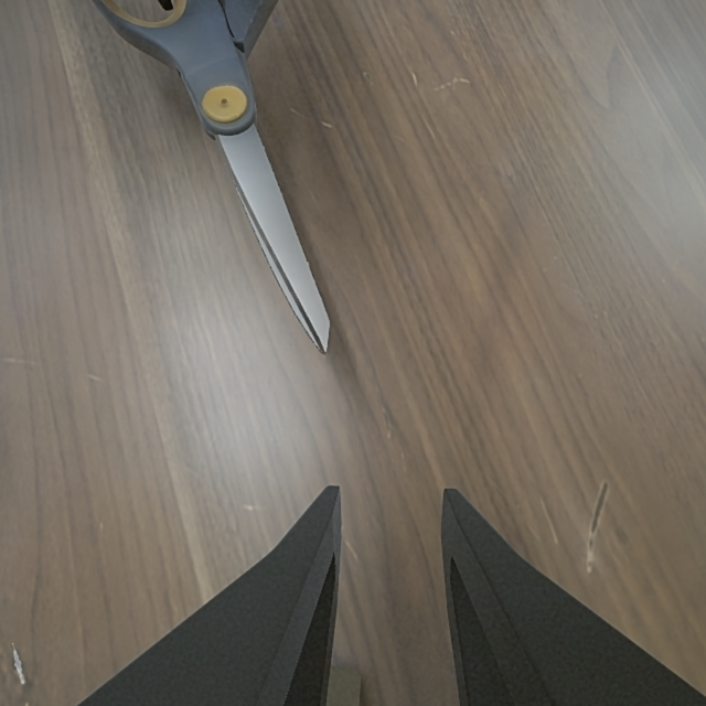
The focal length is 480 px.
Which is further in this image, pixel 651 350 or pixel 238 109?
pixel 651 350

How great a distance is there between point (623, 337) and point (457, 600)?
0.18 meters

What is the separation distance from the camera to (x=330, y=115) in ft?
0.80

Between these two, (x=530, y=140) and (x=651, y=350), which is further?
(x=530, y=140)

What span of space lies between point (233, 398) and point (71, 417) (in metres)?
0.07

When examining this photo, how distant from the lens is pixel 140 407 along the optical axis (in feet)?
0.69

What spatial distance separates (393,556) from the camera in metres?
0.20

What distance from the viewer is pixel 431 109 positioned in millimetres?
247

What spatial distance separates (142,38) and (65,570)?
20.9cm

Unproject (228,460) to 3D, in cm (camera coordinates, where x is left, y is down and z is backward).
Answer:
(5.3, 4.6, -20.7)

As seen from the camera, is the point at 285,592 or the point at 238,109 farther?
the point at 238,109

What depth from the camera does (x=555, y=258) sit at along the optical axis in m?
0.23

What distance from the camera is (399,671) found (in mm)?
193

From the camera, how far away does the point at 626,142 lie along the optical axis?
247mm

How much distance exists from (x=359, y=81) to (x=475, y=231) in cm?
10.0

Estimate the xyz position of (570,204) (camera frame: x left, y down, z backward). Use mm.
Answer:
(-108, -73, -239)

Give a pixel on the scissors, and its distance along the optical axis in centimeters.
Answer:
[220, 63], 17.2 centimeters

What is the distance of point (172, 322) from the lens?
0.717 ft
